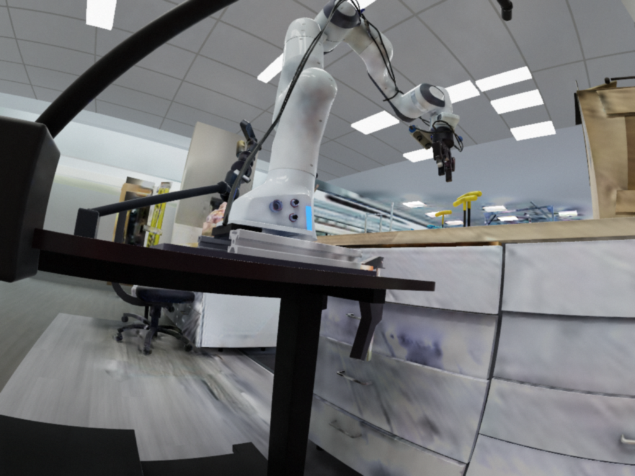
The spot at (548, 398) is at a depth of 15.7 inches.
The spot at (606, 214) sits 16.0 inches from the camera.
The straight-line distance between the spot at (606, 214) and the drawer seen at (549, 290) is 8.3 inches.
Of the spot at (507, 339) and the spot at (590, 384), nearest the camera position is the spot at (590, 384).
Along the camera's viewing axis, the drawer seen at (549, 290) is 17.7 inches out.
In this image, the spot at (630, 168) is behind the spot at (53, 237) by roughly 6.8 inches.
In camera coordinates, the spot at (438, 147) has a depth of 34.0 inches.
